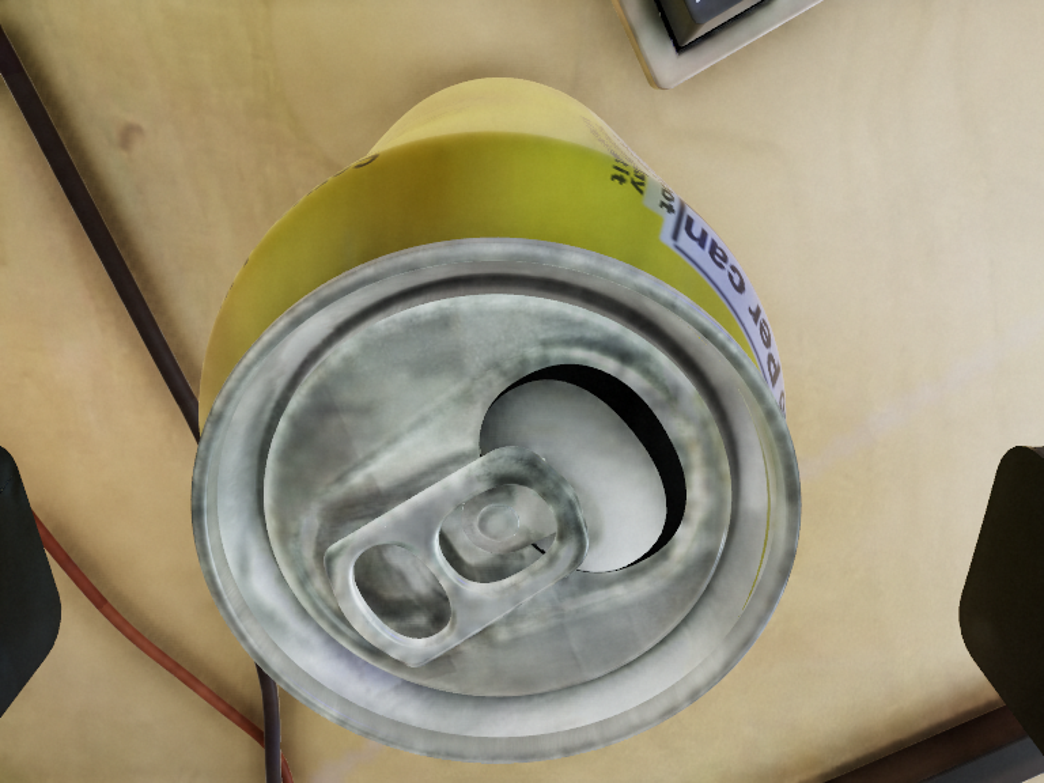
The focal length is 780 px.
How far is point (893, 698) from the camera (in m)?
0.243
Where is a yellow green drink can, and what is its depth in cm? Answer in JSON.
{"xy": [492, 386], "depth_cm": 6.8}
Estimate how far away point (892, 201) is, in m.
0.182
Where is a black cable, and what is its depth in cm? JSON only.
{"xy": [82, 211], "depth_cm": 17.2}
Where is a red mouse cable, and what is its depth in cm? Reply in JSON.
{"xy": [157, 653], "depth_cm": 22.6}
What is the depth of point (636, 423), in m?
0.125
